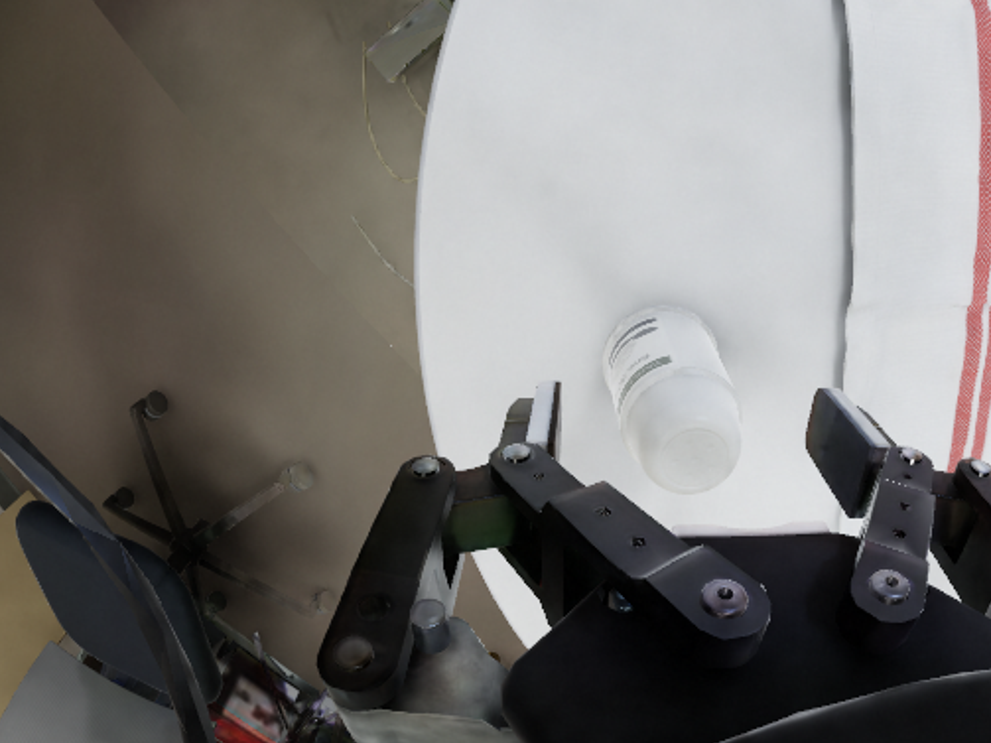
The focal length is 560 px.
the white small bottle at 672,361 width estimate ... 0.037 meters
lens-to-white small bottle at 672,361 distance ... 0.163 meters
